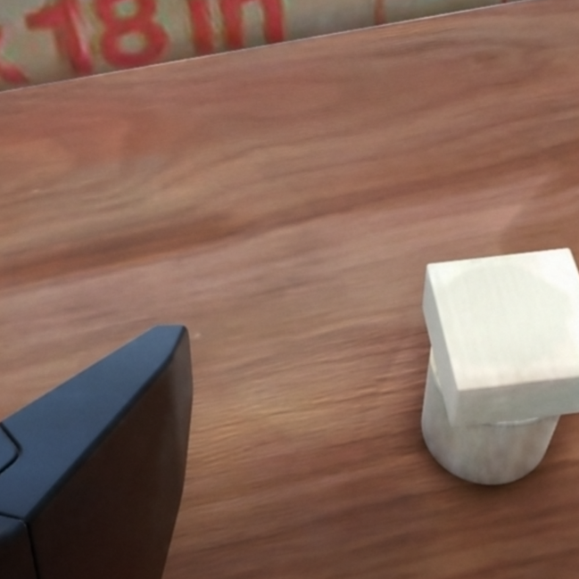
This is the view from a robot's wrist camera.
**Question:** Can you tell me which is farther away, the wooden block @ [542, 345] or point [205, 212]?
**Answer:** point [205, 212]

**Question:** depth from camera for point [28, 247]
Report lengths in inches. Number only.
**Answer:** 9.4

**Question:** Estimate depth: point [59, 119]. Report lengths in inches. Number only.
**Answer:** 10.7

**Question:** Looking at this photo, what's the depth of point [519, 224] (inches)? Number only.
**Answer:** 9.2

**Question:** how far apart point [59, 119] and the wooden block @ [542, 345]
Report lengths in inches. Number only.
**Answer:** 6.9

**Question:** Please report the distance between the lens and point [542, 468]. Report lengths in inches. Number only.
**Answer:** 7.6

